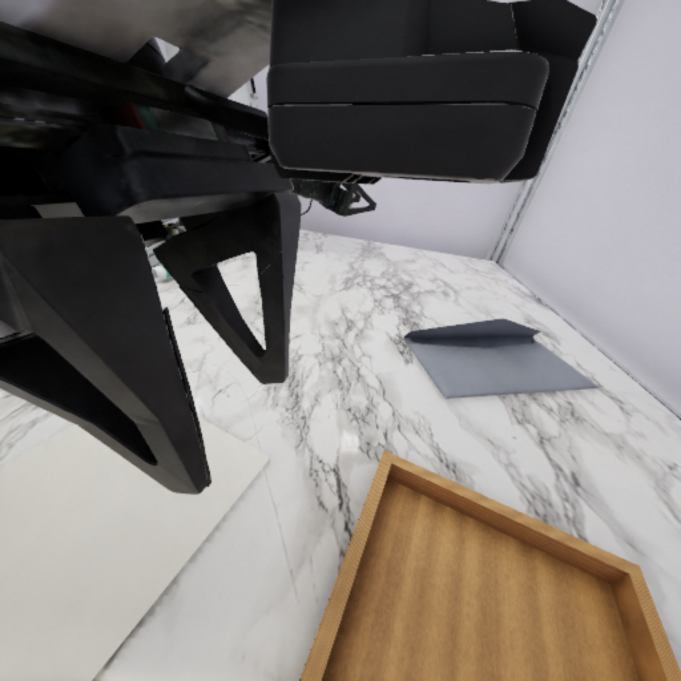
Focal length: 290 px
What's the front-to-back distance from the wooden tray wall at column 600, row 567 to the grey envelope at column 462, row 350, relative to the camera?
210 millimeters.

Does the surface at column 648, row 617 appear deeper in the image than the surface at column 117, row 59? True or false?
True.

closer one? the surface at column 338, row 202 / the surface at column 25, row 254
The surface at column 25, row 254.

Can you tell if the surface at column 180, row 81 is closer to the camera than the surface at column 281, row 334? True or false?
True.

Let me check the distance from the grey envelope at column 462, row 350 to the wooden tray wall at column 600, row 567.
244 millimeters.

